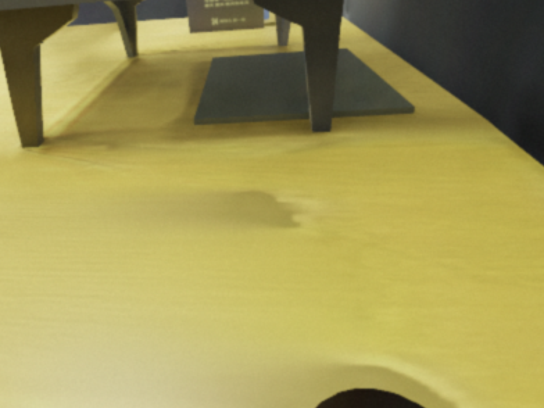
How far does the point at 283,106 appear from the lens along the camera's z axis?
1.168ft

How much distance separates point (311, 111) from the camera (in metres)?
0.313

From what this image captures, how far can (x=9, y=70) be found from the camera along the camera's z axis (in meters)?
0.275

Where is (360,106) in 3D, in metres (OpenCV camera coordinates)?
(0.078, -0.101, 0.350)

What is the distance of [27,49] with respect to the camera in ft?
0.887

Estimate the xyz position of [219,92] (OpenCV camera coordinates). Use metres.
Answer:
(-0.059, -0.135, 0.396)

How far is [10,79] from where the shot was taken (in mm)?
279

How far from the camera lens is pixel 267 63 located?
19.30 inches

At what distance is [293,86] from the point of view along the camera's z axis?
40.3 centimetres

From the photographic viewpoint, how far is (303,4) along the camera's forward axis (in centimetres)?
27.5
